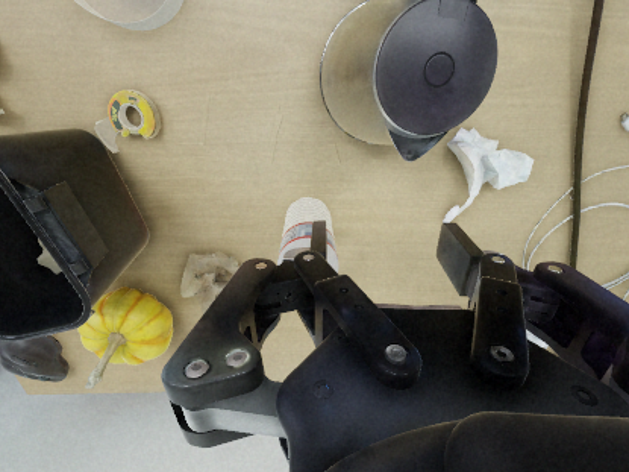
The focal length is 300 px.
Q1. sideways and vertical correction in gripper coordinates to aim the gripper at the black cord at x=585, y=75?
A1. right by 266 millimetres / up by 81 millimetres

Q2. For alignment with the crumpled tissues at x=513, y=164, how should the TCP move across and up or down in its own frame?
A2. right by 195 millimetres / down by 15 millimetres

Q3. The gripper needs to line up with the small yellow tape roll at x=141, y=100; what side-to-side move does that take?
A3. left by 246 millimetres

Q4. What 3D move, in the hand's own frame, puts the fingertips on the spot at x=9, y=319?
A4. left by 368 millimetres / down by 148 millimetres / forward by 83 millimetres

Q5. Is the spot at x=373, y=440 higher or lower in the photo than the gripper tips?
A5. lower

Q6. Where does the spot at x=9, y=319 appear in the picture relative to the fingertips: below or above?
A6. below

